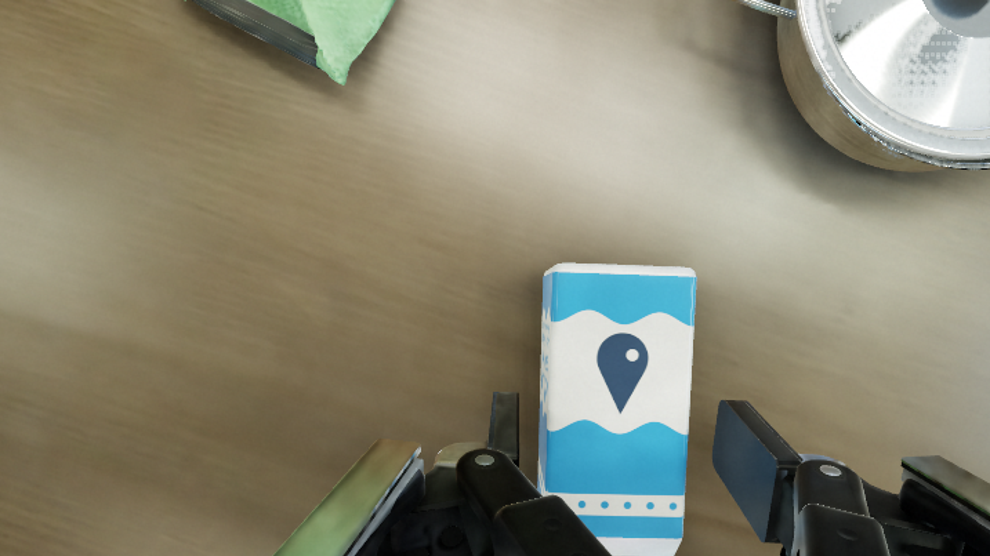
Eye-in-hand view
1. How far should you strafe to line up with the spot at pixel [66, 364]? Report lengths in cm. Just the number. Count right as positive.
-18.5
2. How far should you strafe to line up with the spot at pixel [271, 324]? Report lengths in cm. Just the number. Positive means right.
-11.3
3. How much should the hand move up or down, in its own frame, to line up with the spot at pixel [271, 324]? Report lengths in cm. Just the number. Positive means down.
-1.9
